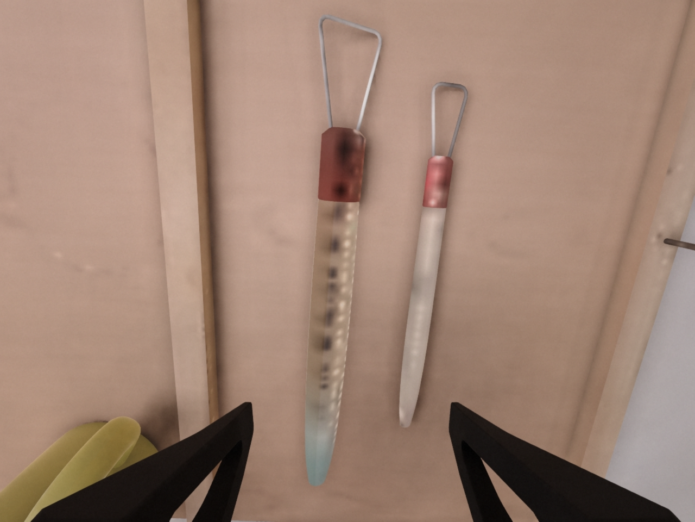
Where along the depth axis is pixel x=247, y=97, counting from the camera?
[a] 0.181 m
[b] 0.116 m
[a]
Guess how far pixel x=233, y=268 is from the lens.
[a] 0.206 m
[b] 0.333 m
[a]
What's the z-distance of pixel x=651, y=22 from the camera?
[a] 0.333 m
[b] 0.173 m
[b]
